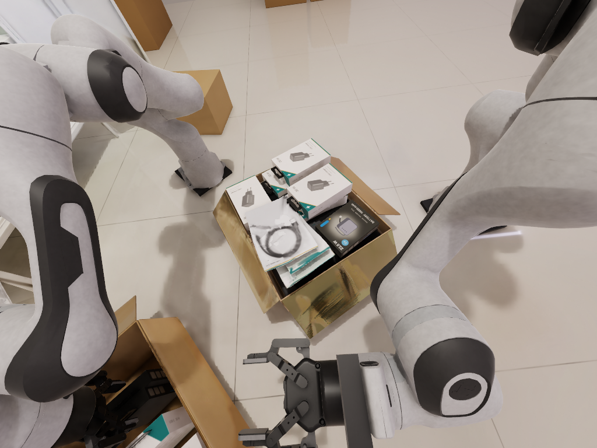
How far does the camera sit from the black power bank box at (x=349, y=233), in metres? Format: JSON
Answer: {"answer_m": 0.540}
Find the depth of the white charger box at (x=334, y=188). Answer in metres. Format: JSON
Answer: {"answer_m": 0.577}
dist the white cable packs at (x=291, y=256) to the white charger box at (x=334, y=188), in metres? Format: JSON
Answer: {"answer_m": 0.224}
